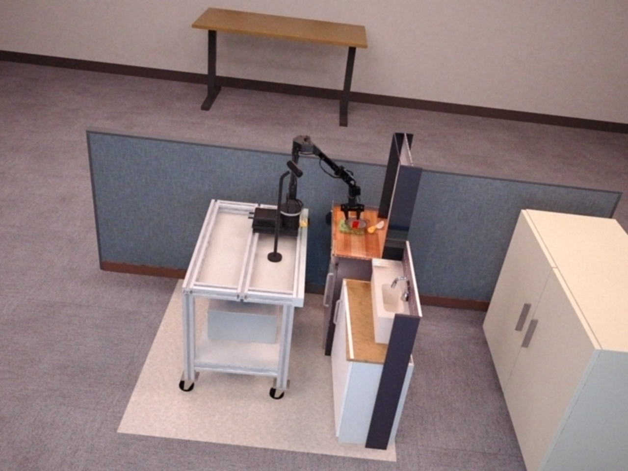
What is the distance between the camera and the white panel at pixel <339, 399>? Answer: around 7 ft
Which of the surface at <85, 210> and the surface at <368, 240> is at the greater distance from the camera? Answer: the surface at <85, 210>
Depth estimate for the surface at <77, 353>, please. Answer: around 8 ft
